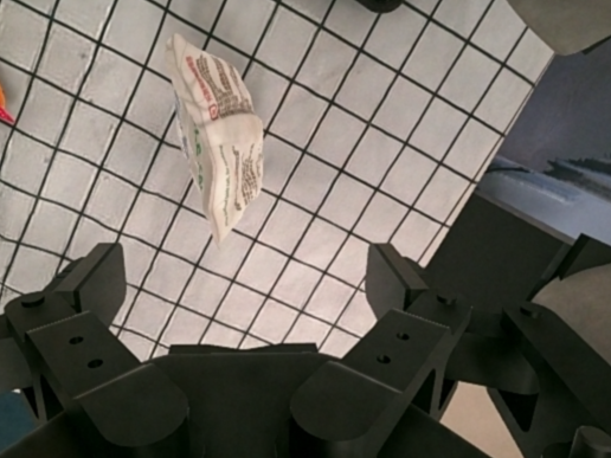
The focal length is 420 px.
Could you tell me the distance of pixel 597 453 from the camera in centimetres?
6.9

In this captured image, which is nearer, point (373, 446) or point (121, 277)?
point (373, 446)

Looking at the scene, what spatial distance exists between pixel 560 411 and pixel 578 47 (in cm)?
16.9

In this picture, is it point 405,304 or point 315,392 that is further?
point 405,304

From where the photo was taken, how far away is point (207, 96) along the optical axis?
0.721 feet

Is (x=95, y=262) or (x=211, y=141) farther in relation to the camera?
(x=211, y=141)

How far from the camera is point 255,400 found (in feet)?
0.242

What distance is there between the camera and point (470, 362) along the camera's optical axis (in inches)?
4.24

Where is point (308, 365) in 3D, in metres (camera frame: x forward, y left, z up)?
(0.084, 0.000, -0.026)

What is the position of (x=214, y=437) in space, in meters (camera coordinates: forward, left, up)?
(0.066, 0.014, -0.032)

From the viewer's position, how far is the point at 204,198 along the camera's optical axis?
0.238m

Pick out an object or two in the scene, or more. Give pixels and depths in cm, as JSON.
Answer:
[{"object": "white bag", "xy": [208, 108], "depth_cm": 21.9}]

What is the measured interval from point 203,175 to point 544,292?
372 mm

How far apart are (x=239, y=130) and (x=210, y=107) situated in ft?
0.104

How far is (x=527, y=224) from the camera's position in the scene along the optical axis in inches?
19.41

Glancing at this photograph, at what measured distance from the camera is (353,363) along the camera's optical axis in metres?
0.075

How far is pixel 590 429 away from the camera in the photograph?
0.236 ft

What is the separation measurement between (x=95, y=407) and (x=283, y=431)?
28 millimetres
